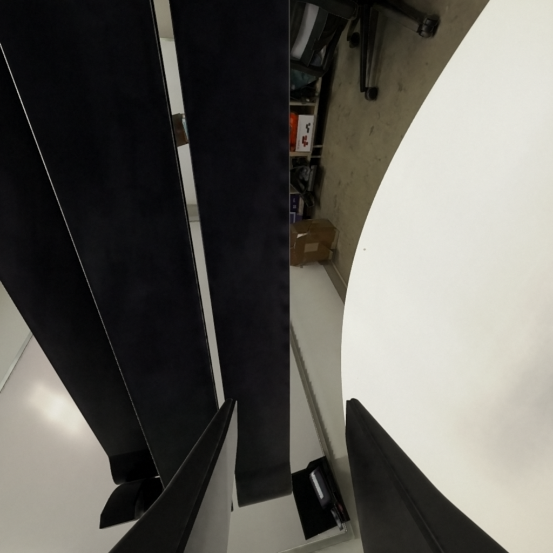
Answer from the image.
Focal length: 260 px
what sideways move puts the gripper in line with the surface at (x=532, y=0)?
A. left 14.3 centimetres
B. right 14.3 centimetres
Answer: B
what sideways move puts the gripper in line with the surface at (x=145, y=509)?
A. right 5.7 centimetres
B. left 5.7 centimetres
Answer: B
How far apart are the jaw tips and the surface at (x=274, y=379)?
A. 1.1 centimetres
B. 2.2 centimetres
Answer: B
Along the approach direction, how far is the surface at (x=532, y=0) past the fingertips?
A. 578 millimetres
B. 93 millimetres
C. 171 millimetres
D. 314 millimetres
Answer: B
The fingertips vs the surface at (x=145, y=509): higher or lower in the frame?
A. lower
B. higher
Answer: B
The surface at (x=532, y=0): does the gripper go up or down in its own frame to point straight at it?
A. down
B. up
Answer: B
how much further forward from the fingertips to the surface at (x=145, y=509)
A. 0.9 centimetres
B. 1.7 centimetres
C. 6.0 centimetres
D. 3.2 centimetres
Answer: D
